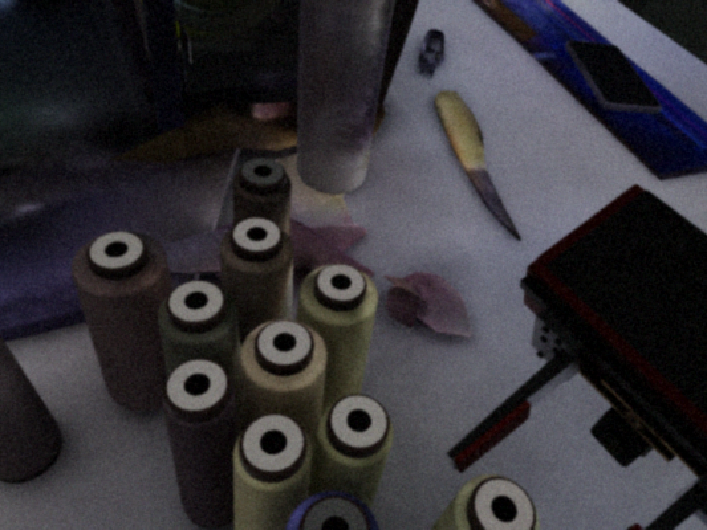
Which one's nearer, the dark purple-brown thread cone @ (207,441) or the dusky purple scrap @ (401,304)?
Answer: dark purple-brown thread cone
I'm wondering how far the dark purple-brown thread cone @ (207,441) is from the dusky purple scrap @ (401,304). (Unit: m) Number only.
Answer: 0.201
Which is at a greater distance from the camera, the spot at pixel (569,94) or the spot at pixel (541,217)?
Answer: spot at pixel (569,94)
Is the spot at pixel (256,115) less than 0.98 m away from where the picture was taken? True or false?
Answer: true
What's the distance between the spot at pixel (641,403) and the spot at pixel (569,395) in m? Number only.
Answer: 0.167
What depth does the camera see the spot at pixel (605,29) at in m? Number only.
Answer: 0.836
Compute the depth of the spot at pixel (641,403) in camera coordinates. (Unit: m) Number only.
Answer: 0.248
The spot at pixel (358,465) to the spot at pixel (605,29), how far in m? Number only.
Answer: 0.820
